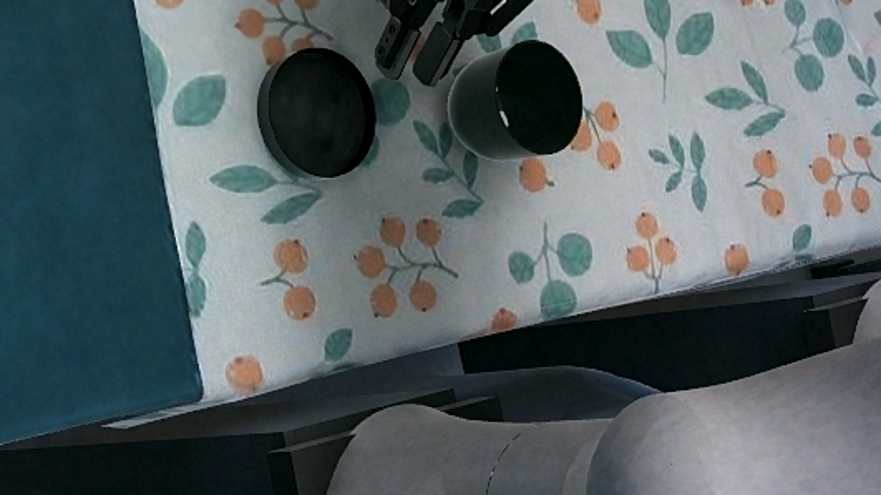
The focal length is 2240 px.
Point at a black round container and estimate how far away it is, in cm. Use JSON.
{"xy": [545, 118], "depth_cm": 152.2}
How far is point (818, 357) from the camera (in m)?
1.112
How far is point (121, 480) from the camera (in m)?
1.558
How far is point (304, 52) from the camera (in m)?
1.445
